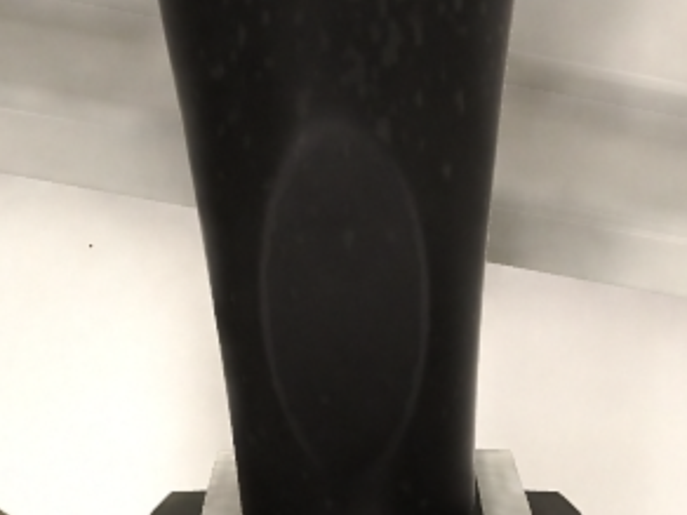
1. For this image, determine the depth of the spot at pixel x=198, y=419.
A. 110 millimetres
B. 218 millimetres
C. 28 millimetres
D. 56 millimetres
B
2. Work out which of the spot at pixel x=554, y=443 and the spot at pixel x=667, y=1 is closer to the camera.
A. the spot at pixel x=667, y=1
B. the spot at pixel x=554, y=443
A
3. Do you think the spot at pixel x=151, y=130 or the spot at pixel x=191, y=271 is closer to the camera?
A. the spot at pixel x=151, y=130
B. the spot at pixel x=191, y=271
A
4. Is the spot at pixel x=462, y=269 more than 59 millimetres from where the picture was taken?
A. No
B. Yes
B
